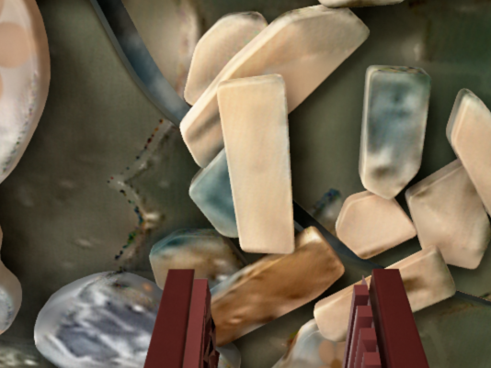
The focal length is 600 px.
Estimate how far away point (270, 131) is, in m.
0.117
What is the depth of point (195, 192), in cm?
12.8
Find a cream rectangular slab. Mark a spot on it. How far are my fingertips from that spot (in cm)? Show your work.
Where the fingertips would meet: pixel (282, 320), depth ≈ 9.5 cm
Cream rectangular slab: pixel (252, 122), depth ≈ 11.6 cm
Forward = object depth - fingertip depth = 11.6 - 9.5 = 2.1 cm
Right of the fingertips ≈ -0.5 cm
Down from the fingertips ≈ -3.5 cm
Distance = √(forward² + right² + down²) = √(2.1² + (-0.5)² + (-3.5)²) = 4.1 cm
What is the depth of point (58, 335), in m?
0.146
